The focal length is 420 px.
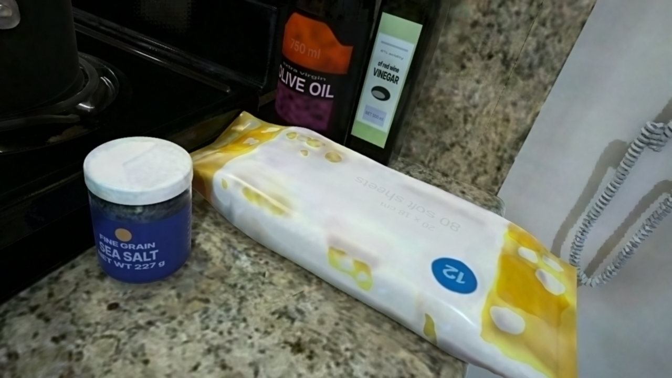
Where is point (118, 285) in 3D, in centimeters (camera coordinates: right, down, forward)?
(-15.2, 6.8, 29.8)

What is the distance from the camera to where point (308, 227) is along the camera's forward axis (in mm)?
315

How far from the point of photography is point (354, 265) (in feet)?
0.99

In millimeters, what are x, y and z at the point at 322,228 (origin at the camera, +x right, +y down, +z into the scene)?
(-10, 29, 314)

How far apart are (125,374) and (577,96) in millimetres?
466

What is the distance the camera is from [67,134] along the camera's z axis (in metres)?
0.33

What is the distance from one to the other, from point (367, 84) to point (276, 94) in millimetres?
98

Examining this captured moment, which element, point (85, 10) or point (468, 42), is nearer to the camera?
point (468, 42)

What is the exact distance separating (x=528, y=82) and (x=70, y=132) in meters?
0.42

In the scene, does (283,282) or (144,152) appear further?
(283,282)

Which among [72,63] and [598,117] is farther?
[598,117]

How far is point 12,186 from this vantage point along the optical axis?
0.919 ft

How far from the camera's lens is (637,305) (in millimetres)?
510

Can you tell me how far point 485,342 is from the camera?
276 millimetres

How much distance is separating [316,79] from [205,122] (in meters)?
0.11

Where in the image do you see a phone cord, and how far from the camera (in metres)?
[658,140], 0.389 metres

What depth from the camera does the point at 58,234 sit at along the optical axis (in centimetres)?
29.6

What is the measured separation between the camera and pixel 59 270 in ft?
0.98
